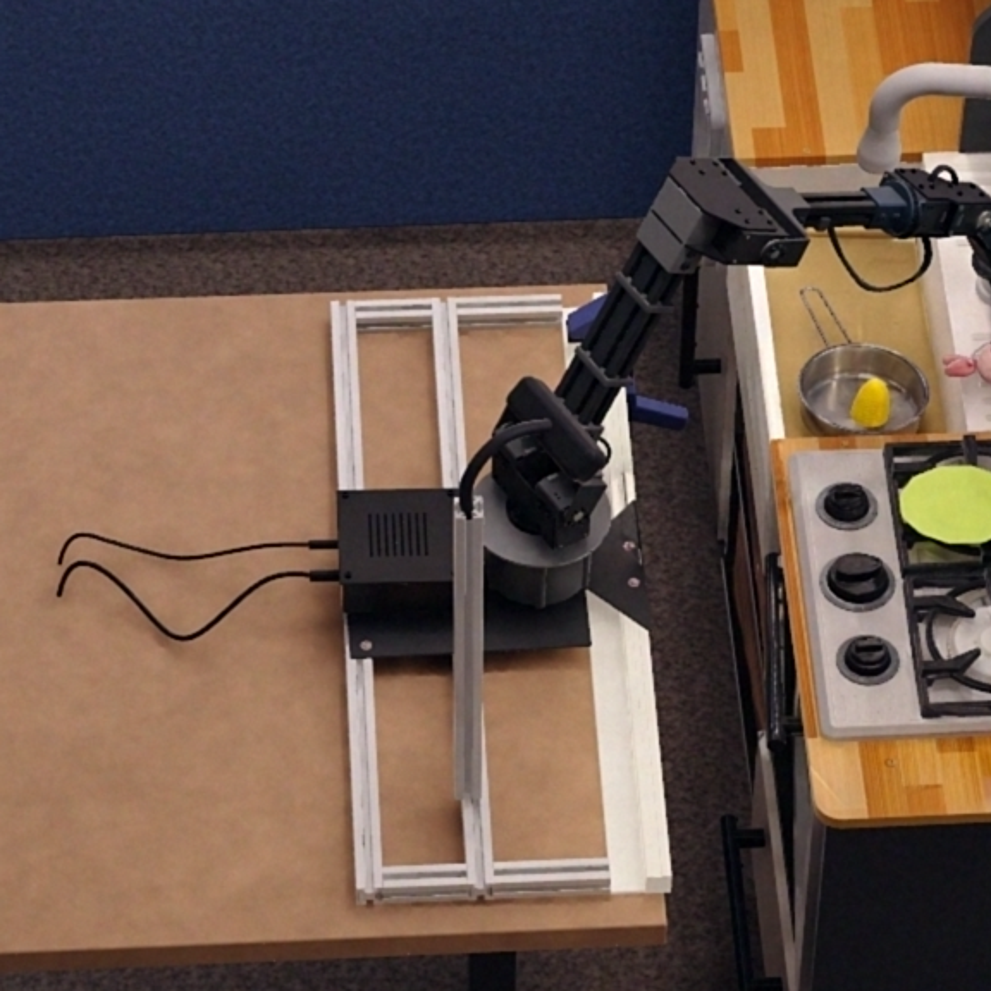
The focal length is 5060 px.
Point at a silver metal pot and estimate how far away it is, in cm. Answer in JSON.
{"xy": [831, 370], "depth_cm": 421.4}
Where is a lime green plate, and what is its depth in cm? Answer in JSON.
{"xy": [984, 498], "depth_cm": 396.9}
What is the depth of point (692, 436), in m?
4.769
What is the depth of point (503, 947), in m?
3.738
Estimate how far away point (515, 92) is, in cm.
477.4
